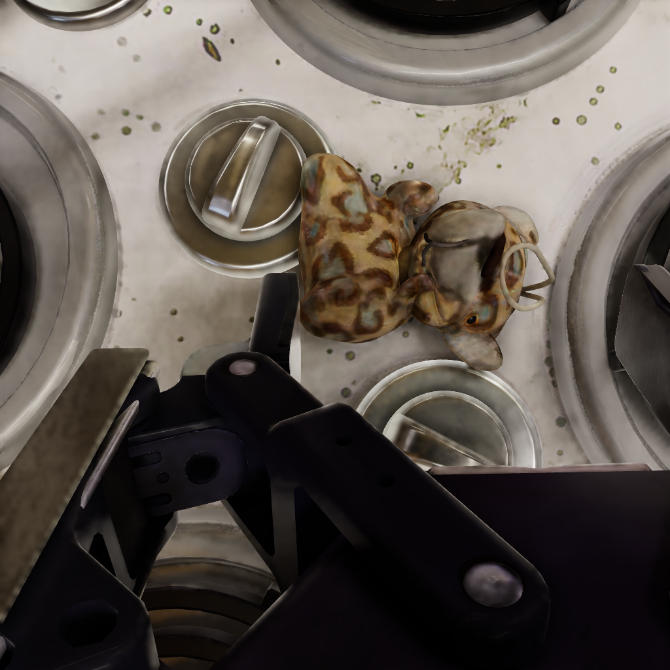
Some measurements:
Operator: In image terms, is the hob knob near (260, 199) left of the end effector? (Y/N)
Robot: Y
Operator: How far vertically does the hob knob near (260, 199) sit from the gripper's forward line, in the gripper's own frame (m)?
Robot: 0.006 m up
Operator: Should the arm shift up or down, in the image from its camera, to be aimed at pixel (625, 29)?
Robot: Up
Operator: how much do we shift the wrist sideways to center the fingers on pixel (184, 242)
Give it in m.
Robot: 0.070 m to the left
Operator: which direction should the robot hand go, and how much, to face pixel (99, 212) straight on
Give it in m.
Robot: 0.094 m to the left, 0.000 m up
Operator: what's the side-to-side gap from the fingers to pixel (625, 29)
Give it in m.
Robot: 0.059 m to the right
